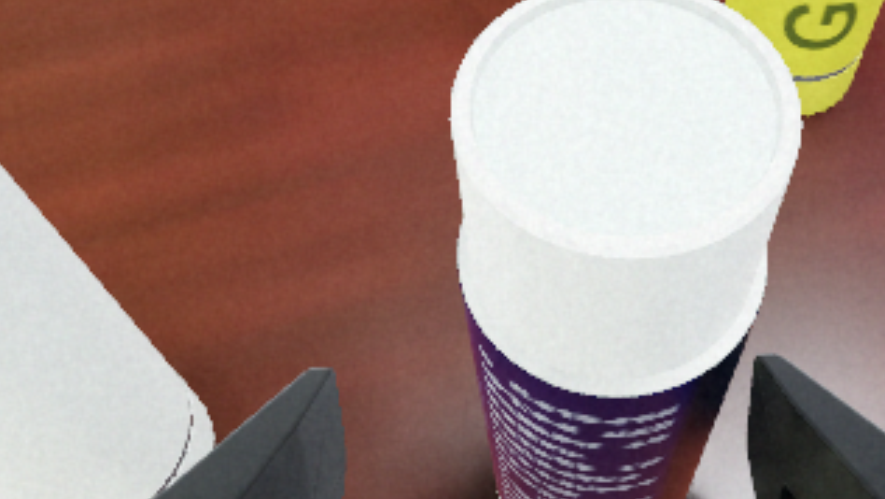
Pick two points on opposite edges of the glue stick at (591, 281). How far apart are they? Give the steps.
Real size ≈ 2.4 cm
Opposite edges: (460, 281), (767, 281)
Size in pixels = 767 − 460 = 307 px
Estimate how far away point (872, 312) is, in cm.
14.9
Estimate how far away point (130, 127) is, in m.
0.171
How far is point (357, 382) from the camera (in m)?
0.143
